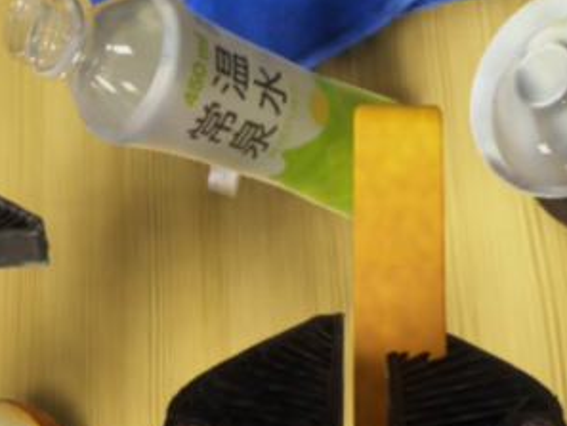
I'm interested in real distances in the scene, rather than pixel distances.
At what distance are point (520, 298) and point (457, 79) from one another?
11.9 cm

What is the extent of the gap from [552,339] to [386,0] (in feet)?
0.632

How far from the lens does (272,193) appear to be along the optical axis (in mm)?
566

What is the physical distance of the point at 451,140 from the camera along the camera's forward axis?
0.488 metres

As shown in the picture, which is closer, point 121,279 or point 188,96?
point 188,96

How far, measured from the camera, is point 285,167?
0.437m

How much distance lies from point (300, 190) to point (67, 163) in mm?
295

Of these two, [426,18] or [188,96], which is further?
[426,18]

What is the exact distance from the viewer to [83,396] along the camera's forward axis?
0.648 m

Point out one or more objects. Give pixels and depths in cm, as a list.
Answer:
- bread slice (405,159): 16.6 cm
- white teacup lid (566,71): 36.9 cm
- water bottle (119,81): 37.1 cm

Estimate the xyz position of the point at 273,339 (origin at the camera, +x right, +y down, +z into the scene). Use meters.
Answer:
(-0.002, 0.021, 0.165)

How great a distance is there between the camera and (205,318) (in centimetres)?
58.4

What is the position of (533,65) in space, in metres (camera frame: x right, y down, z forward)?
(0.097, -0.057, 0.380)

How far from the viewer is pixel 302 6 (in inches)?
21.13

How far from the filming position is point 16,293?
72.2cm

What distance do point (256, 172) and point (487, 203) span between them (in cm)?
11.4

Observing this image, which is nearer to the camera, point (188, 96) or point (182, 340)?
point (188, 96)

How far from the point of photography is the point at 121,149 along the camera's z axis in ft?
2.199
